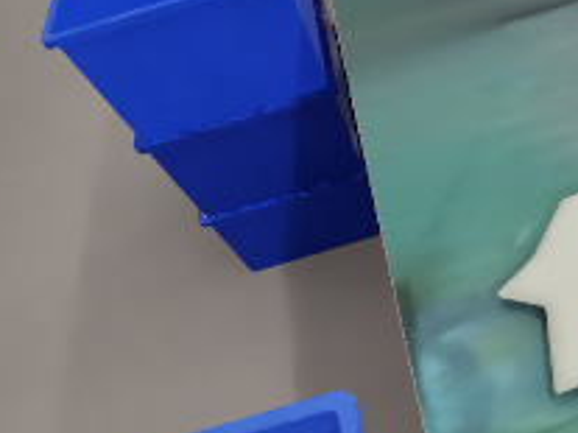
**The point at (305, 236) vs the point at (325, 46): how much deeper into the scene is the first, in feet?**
~0.7 ft

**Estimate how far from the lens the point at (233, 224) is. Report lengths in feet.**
~4.5 ft

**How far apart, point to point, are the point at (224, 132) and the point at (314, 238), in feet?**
~1.2 ft

